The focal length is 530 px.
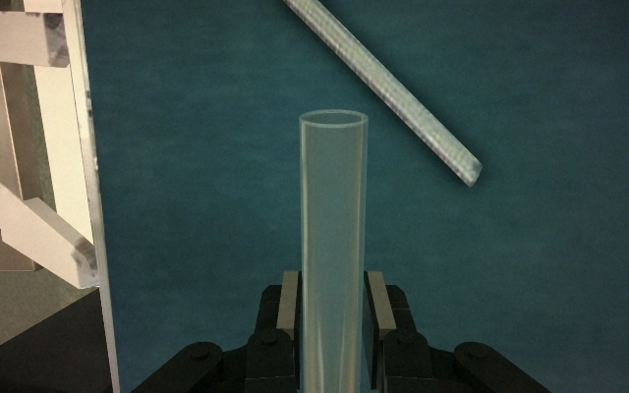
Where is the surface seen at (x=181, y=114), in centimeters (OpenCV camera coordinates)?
(-8.8, -5.4, 35.0)

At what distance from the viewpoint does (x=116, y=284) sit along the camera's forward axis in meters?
0.386

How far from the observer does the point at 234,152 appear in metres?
0.347

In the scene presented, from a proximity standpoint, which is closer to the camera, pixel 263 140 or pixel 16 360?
pixel 263 140

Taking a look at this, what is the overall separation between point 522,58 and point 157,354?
315 millimetres

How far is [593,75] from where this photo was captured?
29.3 cm

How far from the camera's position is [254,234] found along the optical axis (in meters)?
0.355

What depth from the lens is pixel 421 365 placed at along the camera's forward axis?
13.7 centimetres

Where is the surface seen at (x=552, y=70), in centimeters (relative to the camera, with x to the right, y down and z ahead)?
(13.3, -7.0, 29.7)

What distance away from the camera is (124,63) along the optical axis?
1.156 feet

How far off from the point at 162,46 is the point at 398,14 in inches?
5.97

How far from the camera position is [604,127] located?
11.66 inches

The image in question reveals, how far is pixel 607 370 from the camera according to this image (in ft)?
1.054

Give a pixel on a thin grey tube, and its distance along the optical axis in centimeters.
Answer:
(458, 151), 30.3 centimeters

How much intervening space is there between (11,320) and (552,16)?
145.6cm

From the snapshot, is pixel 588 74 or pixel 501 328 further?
pixel 501 328

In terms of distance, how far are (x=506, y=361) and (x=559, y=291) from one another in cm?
20.5

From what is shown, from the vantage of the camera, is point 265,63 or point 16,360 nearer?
point 265,63

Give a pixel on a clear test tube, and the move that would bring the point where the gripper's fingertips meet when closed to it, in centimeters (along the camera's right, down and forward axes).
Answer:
(334, 213), offset (0.0, -3.2, -2.4)
